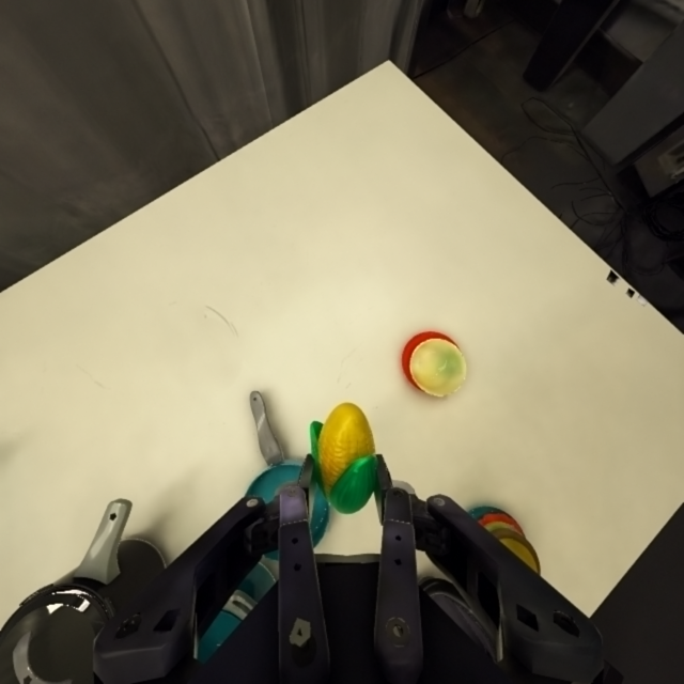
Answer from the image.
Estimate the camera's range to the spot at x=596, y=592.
0.313 m
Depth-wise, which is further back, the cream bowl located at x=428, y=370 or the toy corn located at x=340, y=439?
the cream bowl
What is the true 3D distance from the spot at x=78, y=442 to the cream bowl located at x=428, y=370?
0.529 m
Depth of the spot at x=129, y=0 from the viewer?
0.361 m
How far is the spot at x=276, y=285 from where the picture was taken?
0.383 m
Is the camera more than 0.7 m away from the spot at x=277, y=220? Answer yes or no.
no
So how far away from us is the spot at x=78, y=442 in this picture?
0.331 m
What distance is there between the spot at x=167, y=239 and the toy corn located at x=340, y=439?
0.461 m
